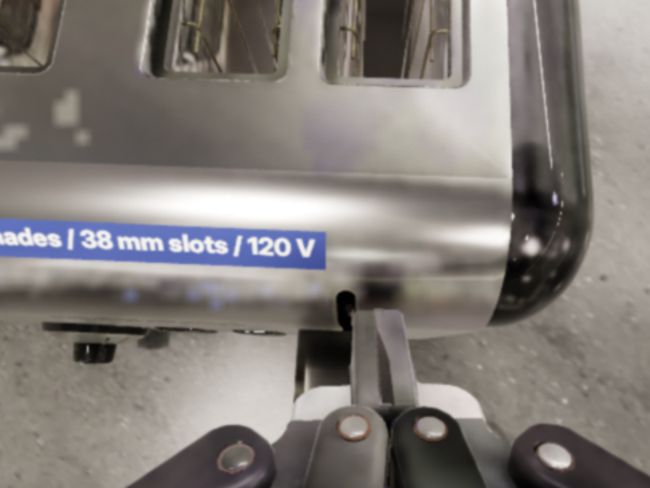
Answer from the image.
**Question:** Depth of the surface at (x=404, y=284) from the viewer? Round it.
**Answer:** I'd say 5 in.

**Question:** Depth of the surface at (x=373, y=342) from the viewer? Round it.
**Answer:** I'd say 4 in.

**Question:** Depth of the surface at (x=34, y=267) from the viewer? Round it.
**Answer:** I'd say 5 in.

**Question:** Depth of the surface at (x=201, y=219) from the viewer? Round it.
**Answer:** I'd say 5 in.

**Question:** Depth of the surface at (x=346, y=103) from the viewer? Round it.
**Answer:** I'd say 5 in.

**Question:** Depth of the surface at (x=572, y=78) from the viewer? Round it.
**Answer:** I'd say 5 in.

